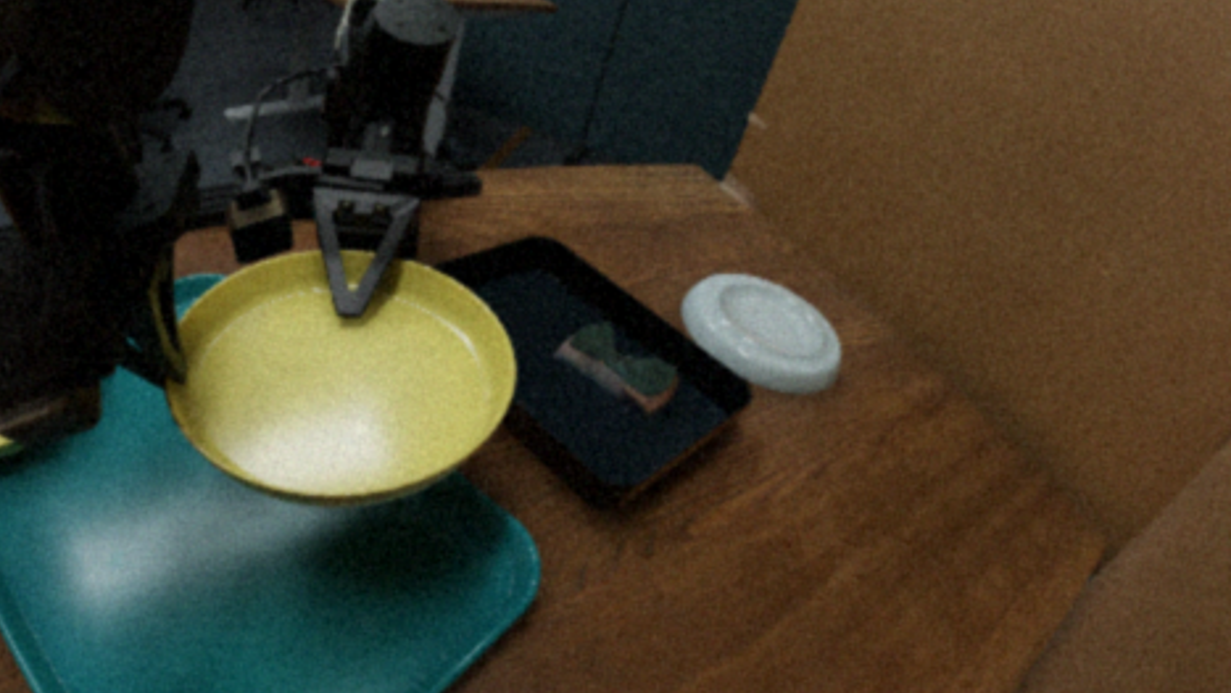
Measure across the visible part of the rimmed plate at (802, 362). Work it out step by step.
True size ≈ 17.5 cm
Edge pixels: (698, 283), (832, 383)
Size in pixels = √((832 - 698)² + (383 - 283)²) = 167 px
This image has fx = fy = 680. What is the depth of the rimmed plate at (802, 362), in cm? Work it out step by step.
Depth = focal length · true size / size in pixels = 680 · 17.5 / 167 = 71.3 cm
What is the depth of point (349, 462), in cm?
29.9
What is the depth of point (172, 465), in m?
0.38
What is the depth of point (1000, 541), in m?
0.59
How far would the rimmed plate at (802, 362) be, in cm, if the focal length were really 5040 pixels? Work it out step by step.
Depth = focal length · true size / size in pixels = 5040 · 17.5 / 167 = 528.1 cm
